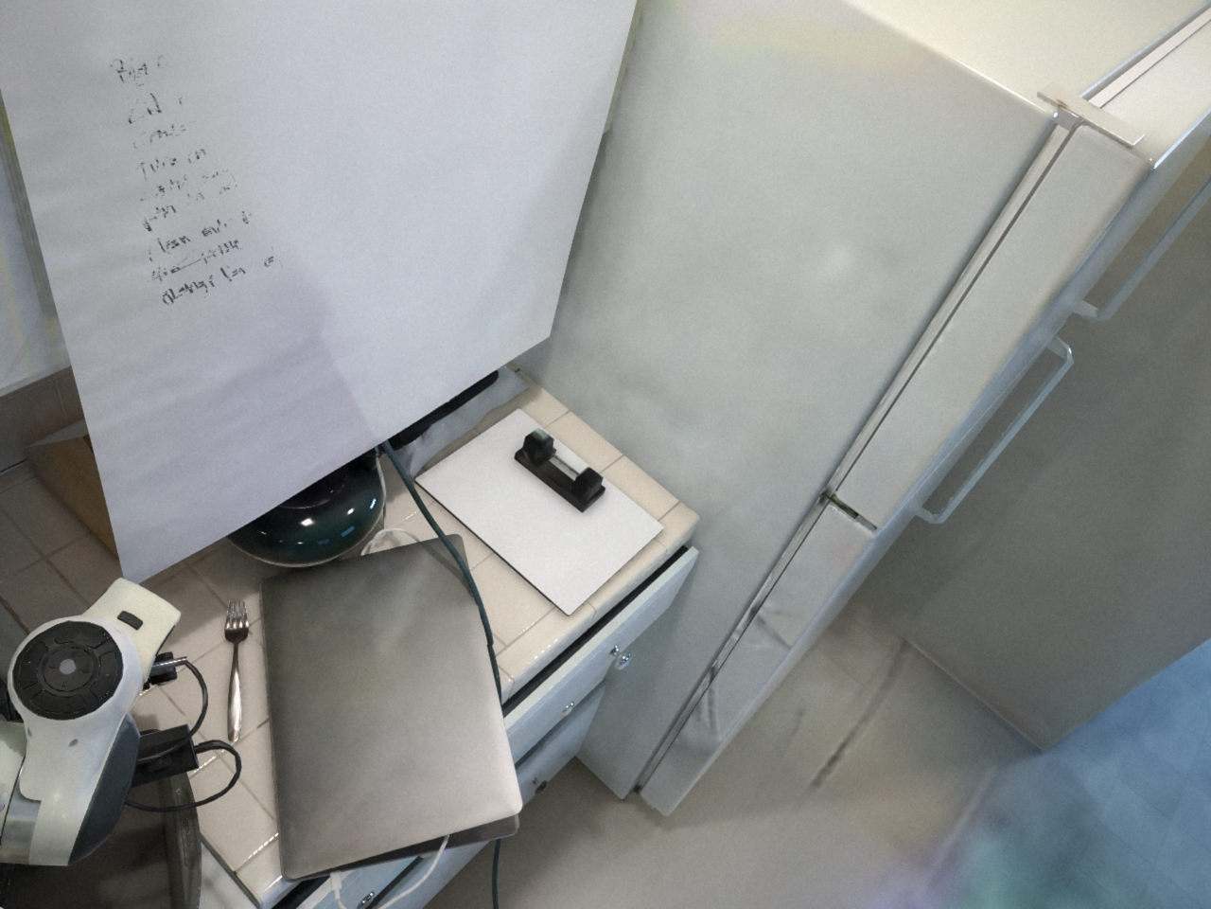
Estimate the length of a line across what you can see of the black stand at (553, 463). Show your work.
Actual size ≈ 13.4 cm
Endpoints: (524, 440), (597, 499)
Apparent size = √((597 − 524)² + (499 − 440)²) = 94 px
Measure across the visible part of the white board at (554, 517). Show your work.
Actual size ≈ 29.0 cm
Endpoints: (468, 442), (616, 572)
Apparent size = √((616 − 468)² + (572 − 442)²) = 197 px
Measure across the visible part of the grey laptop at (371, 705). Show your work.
Actual size ≈ 35.7 cm
Endpoints: (338, 560), (406, 858)
Apparent size = √((406 − 338)² + (858 − 560)²) = 306 px
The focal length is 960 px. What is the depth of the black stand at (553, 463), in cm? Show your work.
Depth = focal length × actual size ÷ apparent size = 960 × 13.4 ÷ 94 = 136.9 cm
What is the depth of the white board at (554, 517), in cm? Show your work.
Depth = focal length × actual size ÷ apparent size = 960 × 29.0 ÷ 197 = 141.3 cm
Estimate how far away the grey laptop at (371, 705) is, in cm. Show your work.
Depth = focal length × actual size ÷ apparent size = 960 × 35.7 ÷ 306 = 112.0 cm
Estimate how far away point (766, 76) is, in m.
1.003
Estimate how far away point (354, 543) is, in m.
1.186
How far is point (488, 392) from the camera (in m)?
1.456
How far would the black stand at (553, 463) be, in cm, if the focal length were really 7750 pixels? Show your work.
Depth = focal length × actual size ÷ apparent size = 7750 × 13.4 ÷ 94 = 1104.8 cm
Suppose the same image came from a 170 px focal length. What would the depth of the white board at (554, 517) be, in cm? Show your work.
Depth = focal length × actual size ÷ apparent size = 170 × 29.0 ÷ 197 = 25.0 cm
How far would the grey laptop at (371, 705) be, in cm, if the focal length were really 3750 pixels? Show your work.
Depth = focal length × actual size ÷ apparent size = 3750 × 35.7 ÷ 306 = 437.5 cm
